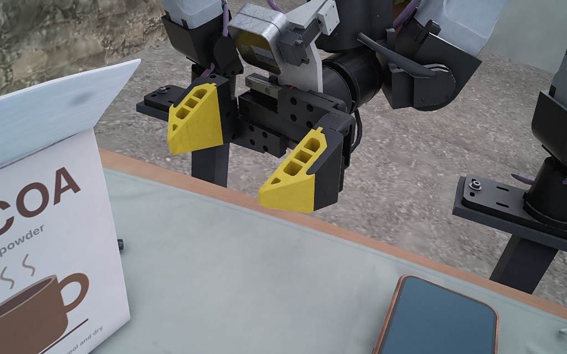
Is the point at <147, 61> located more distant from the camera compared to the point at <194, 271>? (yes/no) yes
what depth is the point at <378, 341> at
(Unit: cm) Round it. 32 centimetres
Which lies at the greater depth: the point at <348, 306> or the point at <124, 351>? the point at <348, 306>
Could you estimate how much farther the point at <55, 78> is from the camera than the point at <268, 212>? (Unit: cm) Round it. 117 centimetres
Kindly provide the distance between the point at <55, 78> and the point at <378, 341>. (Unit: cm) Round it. 168 centimetres
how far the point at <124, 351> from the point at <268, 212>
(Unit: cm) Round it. 21 centimetres
